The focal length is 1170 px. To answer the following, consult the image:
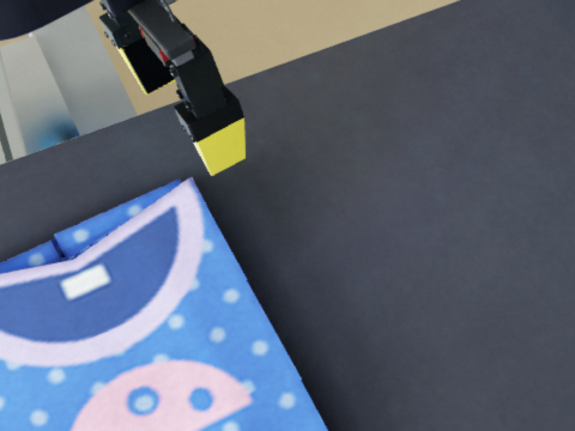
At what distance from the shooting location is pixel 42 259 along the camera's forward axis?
2.295 feet

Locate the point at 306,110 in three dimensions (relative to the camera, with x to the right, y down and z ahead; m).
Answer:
(0.012, -0.069, 0.770)

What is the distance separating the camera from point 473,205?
2.459 feet

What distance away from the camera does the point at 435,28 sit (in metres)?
0.808

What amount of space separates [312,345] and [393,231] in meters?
0.093

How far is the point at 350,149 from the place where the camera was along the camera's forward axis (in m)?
0.760

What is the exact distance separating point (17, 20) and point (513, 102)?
0.384m

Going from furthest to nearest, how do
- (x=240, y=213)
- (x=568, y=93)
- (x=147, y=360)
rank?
(x=568, y=93), (x=240, y=213), (x=147, y=360)

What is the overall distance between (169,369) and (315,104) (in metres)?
0.212

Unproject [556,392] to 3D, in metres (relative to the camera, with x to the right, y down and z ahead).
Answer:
(0.161, 0.106, 0.699)

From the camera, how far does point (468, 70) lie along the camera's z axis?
2.607ft

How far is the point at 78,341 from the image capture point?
26.22 inches

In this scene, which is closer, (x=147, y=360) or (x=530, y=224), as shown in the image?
(x=147, y=360)

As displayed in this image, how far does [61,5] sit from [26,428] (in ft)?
0.810

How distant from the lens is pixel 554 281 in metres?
0.730

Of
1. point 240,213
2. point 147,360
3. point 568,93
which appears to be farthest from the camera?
point 568,93

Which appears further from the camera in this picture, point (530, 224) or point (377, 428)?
point (530, 224)

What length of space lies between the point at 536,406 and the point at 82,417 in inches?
10.45

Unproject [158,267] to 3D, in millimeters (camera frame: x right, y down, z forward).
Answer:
(-76, 31, 690)

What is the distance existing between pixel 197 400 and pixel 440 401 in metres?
0.145

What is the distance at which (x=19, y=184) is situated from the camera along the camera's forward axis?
731mm

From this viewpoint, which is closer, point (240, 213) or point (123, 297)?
point (123, 297)

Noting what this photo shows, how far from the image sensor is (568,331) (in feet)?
2.351
